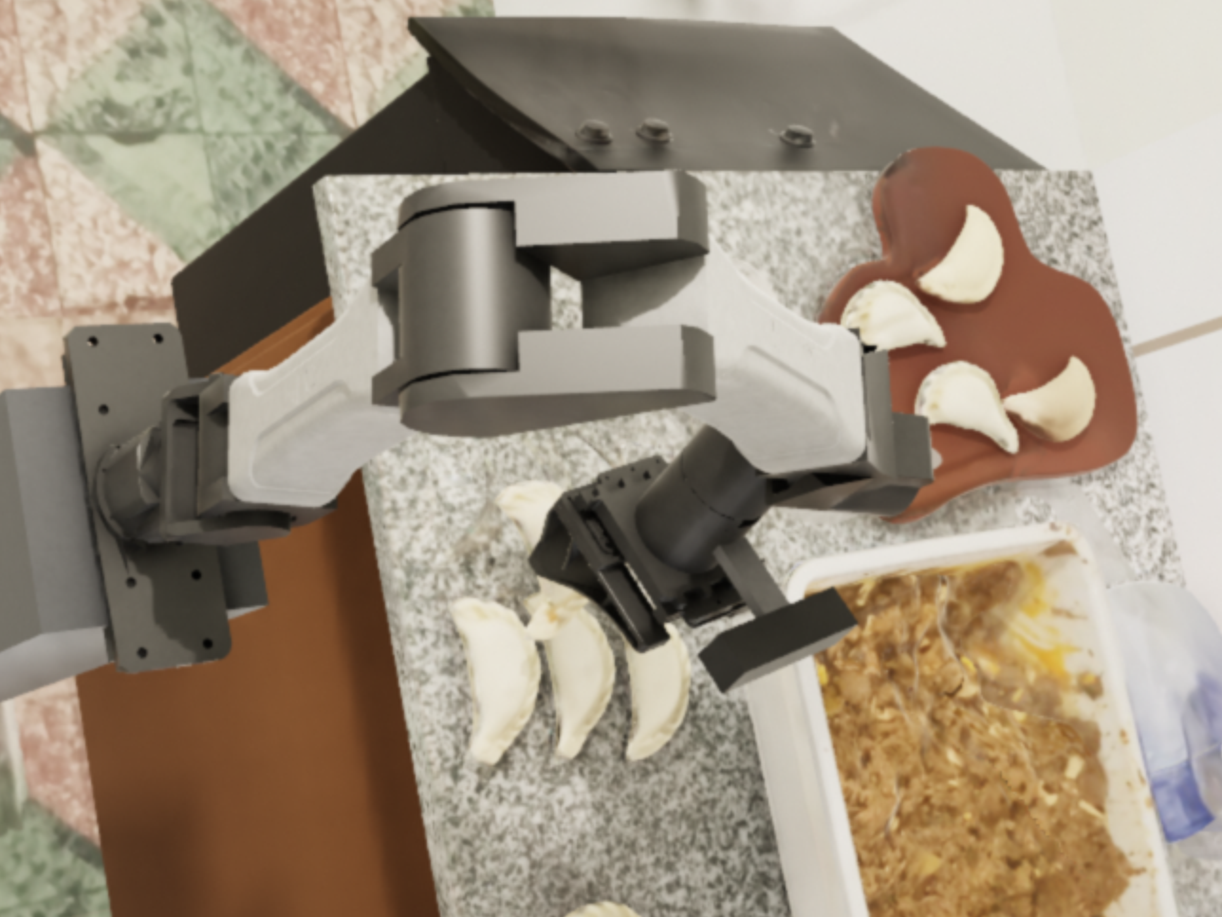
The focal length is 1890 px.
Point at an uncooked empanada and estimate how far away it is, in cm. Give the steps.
Pixel: (494, 644)
Edges: (490, 600), (505, 749)
Size in pixels = √((505 − 490)² + (749 − 600)²) = 150 px
Physical size ≈ 9.3 cm
Depth = focal length × physical size / size in pixels = 1890 × 9.3 / 150 = 117.2 cm
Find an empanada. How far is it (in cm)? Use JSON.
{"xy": [1065, 395], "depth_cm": 144.4}
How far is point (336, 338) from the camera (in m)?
0.829
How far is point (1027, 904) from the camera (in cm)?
131.7
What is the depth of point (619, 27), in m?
1.653
